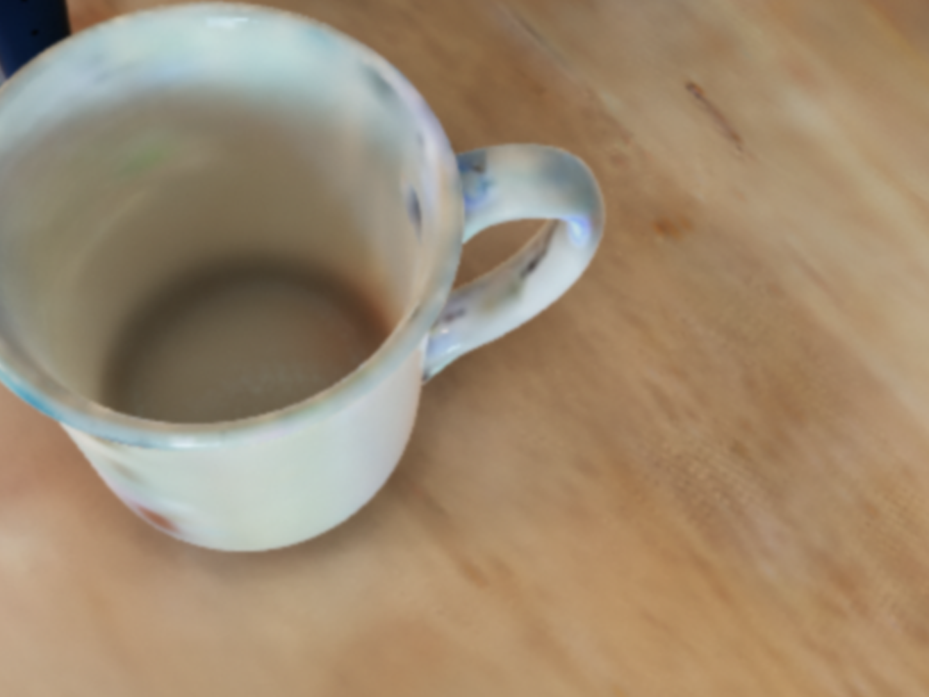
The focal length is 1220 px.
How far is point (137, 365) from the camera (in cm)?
27.2
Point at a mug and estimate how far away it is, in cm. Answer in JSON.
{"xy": [222, 395], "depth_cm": 27.3}
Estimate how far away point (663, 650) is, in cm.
27.0
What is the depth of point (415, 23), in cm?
33.3
